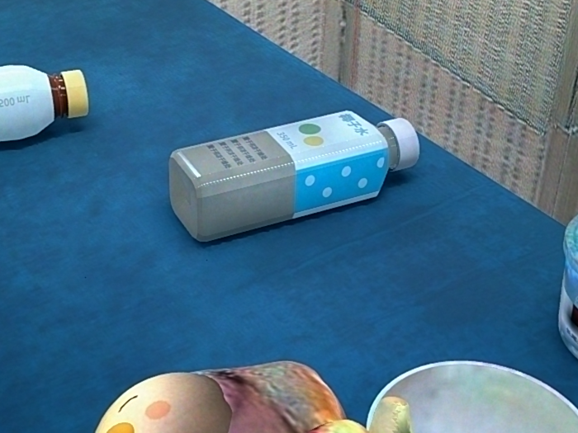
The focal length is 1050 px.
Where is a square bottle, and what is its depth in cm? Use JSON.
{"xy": [235, 185], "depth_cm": 75.8}
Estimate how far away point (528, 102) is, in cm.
117.9
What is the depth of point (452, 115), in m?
1.37
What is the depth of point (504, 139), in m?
1.24
